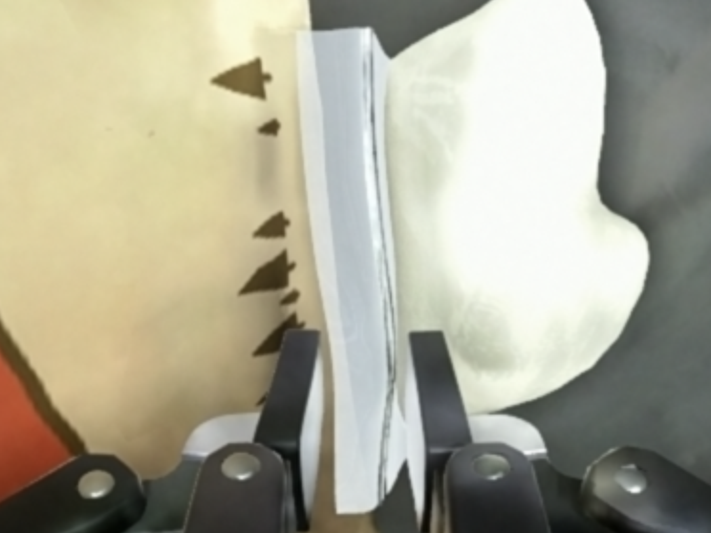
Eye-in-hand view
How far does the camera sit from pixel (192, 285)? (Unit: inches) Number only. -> 5
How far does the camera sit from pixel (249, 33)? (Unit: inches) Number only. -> 5
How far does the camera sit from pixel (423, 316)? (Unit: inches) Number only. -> 7
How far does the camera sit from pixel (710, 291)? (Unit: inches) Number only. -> 6
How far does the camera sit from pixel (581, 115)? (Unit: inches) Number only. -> 5
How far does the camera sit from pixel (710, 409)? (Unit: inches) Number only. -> 6
